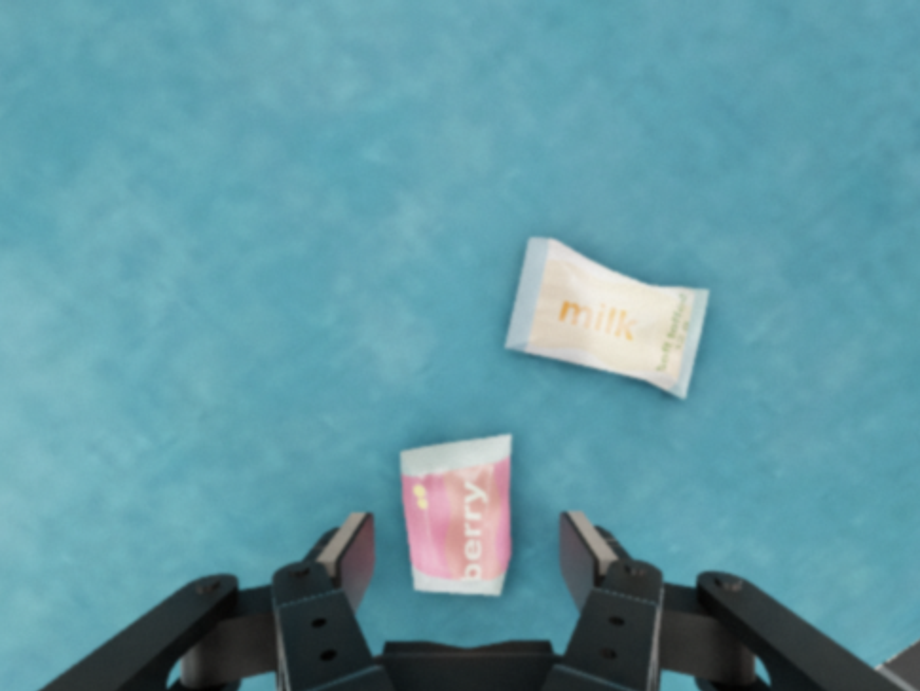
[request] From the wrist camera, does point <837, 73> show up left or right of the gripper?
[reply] right
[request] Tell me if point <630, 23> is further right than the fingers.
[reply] yes
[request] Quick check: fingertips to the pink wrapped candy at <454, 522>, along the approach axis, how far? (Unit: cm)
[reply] 1.0 cm
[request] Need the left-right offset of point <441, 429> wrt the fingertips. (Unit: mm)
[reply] left 10 mm
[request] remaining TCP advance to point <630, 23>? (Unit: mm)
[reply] 25 mm
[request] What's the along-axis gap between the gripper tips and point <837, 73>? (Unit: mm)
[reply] 25 mm
